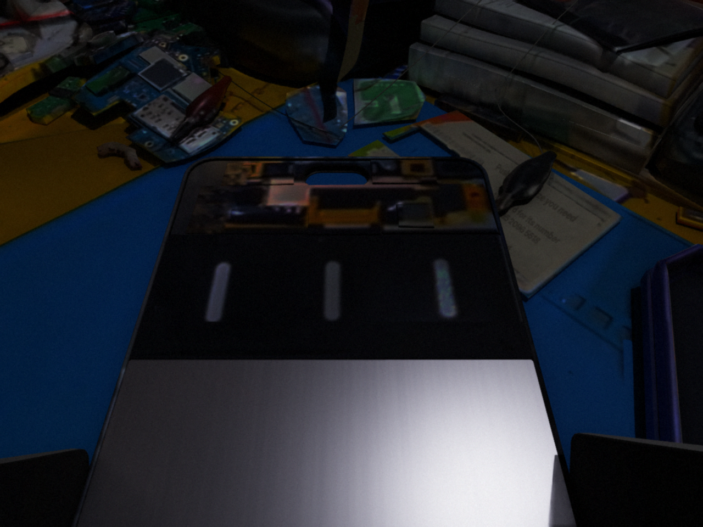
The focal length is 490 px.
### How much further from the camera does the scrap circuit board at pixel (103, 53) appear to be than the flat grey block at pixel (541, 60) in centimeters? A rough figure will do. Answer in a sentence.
Measured from the camera, the scrap circuit board at pixel (103, 53) sits behind the flat grey block at pixel (541, 60) by 3 cm.

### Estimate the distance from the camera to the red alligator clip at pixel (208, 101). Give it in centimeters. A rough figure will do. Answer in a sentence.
In camera coordinates, the red alligator clip at pixel (208, 101) has a depth of 19 cm.

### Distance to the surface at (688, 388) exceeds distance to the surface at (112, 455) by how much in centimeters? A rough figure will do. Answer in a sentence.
From the viewpoint, the surface at (688, 388) is farther than the surface at (112, 455) by approximately 4 cm.

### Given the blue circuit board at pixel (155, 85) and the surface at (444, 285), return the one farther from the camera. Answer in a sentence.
Given the blue circuit board at pixel (155, 85) and the surface at (444, 285), the farther one from the lens is the blue circuit board at pixel (155, 85).

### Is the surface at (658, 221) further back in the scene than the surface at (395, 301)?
Yep

